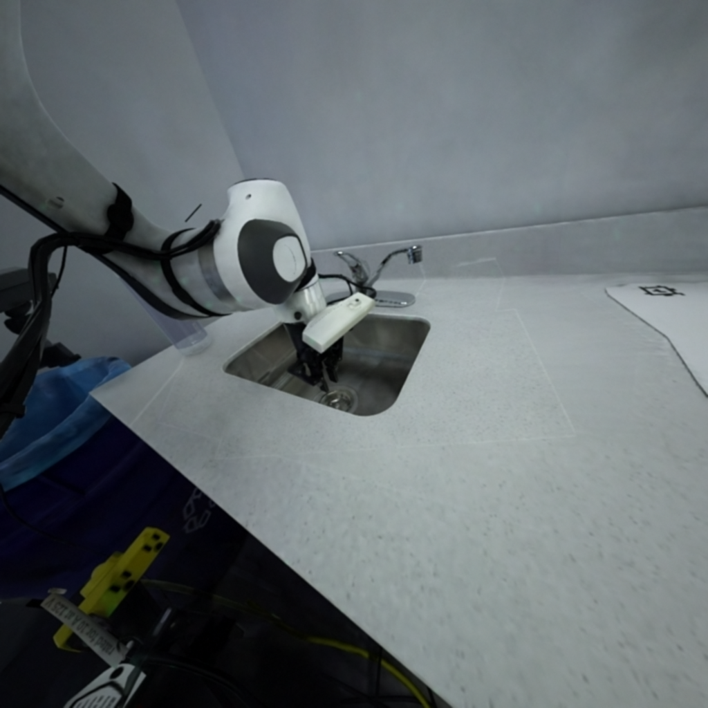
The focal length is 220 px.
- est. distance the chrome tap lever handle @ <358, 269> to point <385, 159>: 0.261 meters.
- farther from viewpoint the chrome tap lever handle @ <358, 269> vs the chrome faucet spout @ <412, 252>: The chrome tap lever handle.
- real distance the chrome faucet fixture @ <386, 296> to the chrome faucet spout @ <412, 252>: 0.192 meters.
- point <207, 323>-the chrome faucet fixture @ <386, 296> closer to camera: The chrome faucet fixture @ <386, 296>.
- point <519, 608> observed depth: 0.139 meters.
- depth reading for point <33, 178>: 0.152 meters.
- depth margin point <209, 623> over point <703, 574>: 0.148 meters.
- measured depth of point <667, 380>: 0.238 meters.
